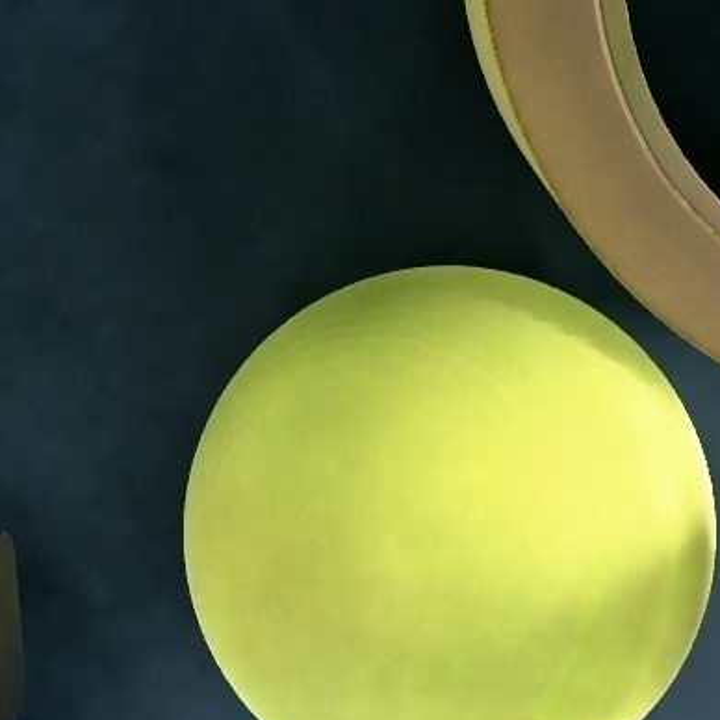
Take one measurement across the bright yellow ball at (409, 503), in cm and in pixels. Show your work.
Real span: about 5.9 cm
Opposite edges: (186, 503), (713, 503)
Span in the image = 713 - 186 = 527 px
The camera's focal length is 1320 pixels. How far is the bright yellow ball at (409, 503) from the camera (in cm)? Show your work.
Distance = focal length * real span / span in the image = 1320 * 5.9 / 527 = 14.8 cm
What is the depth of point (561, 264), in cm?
18.9
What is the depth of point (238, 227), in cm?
18.7
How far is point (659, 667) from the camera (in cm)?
14.6
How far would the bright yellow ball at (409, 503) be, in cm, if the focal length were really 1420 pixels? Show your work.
Distance = focal length * real span / span in the image = 1420 * 5.9 / 527 = 15.9 cm
